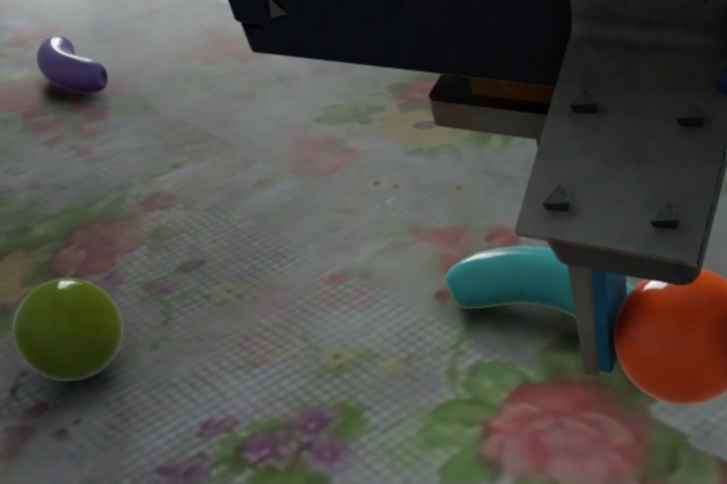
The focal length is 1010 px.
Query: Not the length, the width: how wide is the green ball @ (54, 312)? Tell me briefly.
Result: Side to side, the width of the green ball @ (54, 312) is about 1.3 inches.
